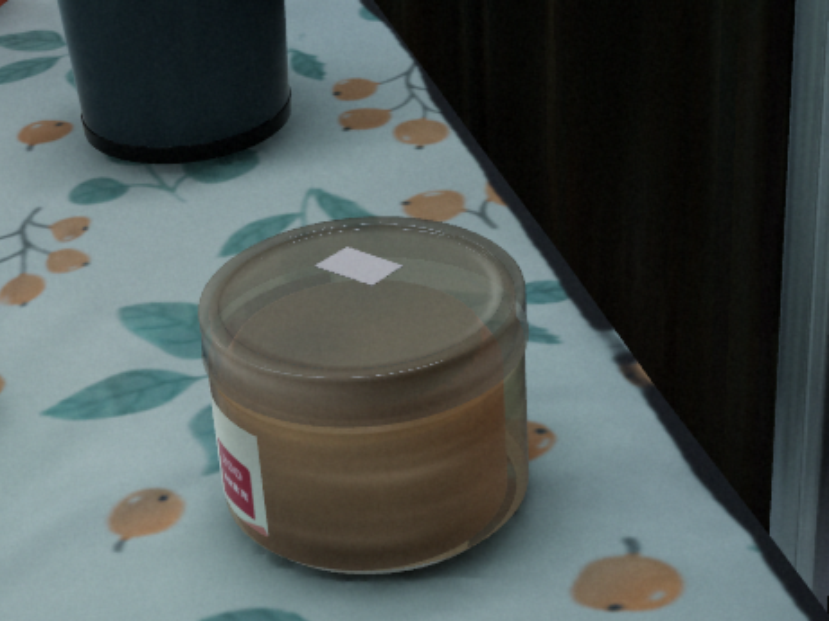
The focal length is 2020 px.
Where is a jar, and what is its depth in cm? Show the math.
Pixel: (340, 499)
Edges: (221, 482), (528, 457)
Span in the image = sqrt((528 - 221)^2 + (482 - 457)^2) = 308 px
Actual span ≈ 8.1 cm
Distance from the camera = focal length * actual span / span in the image = 2020 * 8.1 / 308 = 53.1 cm
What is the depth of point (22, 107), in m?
0.81
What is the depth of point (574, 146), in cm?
127.6
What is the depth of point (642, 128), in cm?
123.7
